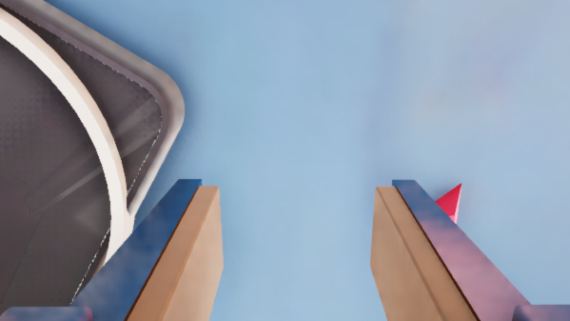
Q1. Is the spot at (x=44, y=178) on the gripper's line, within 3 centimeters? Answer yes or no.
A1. no

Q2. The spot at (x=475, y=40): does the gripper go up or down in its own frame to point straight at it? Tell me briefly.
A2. Move the gripper up.

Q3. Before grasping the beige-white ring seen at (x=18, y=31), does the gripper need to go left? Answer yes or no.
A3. yes

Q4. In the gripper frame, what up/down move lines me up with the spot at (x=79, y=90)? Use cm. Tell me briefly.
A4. Move the gripper 2.0 centimeters up.

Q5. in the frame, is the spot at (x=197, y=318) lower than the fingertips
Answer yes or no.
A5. Yes.

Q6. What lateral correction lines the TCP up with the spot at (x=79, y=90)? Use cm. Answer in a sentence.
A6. The lateral offset of the spot at (x=79, y=90) from the gripper fingertips is 4.2 centimeters to the left.

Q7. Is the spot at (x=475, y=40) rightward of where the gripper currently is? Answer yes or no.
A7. yes

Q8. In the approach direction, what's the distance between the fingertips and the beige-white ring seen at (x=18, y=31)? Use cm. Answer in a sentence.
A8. Along the gripper's pointing direction, the beige-white ring seen at (x=18, y=31) lies ahead of the fingertips by 2.1 centimeters.

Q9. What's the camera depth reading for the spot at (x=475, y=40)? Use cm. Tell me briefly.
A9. The spot at (x=475, y=40) is at a depth of 11.1 centimeters.

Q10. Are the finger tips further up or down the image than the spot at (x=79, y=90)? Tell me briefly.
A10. The finger tips are further down in the image.

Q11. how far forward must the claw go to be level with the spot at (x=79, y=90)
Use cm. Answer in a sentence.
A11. The approach depth from the fingertips to the spot at (x=79, y=90) is about 2.3 centimeters.

